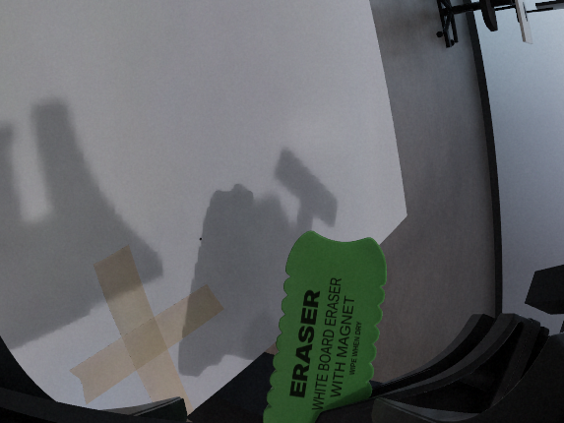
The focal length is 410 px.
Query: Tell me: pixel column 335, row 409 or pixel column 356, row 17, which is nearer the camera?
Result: pixel column 335, row 409
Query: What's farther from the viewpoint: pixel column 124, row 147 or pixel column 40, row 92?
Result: pixel column 124, row 147
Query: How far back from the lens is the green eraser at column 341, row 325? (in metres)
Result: 0.212
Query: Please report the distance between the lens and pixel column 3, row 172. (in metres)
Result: 0.169
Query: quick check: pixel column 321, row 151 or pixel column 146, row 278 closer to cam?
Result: pixel column 146, row 278
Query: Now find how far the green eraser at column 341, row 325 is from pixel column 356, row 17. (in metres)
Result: 0.364
